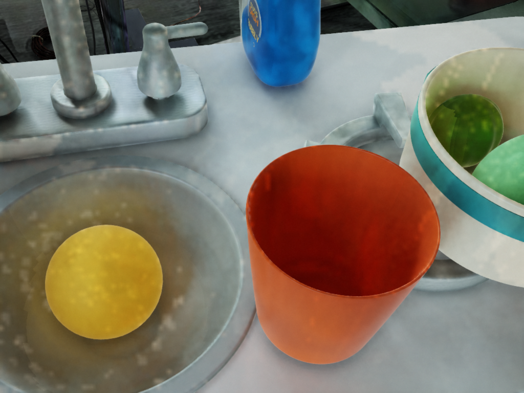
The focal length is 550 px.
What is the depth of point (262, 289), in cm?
22.7
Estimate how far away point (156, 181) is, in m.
0.343
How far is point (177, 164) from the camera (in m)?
0.342
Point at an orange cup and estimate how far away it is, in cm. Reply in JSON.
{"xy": [332, 238], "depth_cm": 28.4}
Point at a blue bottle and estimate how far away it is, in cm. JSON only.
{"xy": [293, 32], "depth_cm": 36.1}
